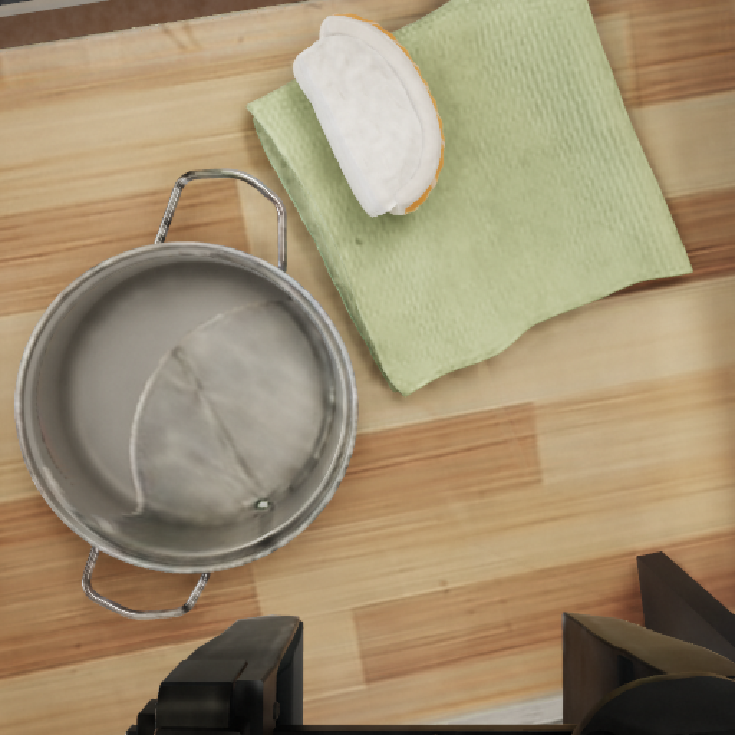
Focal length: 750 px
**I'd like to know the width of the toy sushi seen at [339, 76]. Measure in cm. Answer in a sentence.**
The width across the toy sushi seen at [339, 76] works out to 3.3 cm.

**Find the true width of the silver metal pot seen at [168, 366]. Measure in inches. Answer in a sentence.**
The estimated width of the silver metal pot seen at [168, 366] is 3.8 in.

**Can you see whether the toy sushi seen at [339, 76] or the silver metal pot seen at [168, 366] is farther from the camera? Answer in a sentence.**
Seen from the camera, of the toy sushi seen at [339, 76] and the silver metal pot seen at [168, 366] the further one is the silver metal pot.

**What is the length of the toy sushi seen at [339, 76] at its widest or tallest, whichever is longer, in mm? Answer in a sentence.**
A ruler laid along the toy sushi seen at [339, 76] would read about 55 mm.

